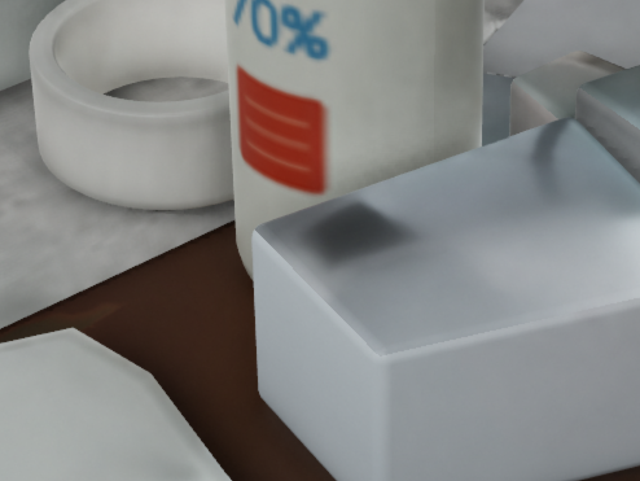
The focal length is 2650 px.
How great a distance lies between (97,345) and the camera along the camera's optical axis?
0.55 metres

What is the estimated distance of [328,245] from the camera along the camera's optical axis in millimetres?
517

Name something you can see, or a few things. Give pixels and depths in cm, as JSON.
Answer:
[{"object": "small white box", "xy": [399, 320], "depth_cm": 49.7}]

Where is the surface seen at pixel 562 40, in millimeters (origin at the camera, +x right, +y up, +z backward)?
(56, 46, -611)

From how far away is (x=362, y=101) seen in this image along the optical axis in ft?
1.75

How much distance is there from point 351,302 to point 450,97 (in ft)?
0.20

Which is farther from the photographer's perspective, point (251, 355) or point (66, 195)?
point (66, 195)

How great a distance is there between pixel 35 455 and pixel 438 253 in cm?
8.7

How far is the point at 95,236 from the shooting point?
0.59 metres

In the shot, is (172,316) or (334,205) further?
(172,316)

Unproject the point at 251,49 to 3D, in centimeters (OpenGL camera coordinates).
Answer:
(-1.4, 3.9, -53.9)

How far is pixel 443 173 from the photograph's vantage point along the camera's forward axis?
53.6 cm

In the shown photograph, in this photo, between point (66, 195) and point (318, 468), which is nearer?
point (318, 468)

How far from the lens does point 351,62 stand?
1.734 feet

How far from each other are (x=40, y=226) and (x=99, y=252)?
0.054ft

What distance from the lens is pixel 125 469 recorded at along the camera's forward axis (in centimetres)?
50.7

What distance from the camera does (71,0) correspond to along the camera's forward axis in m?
0.62

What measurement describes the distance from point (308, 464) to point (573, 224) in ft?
0.24
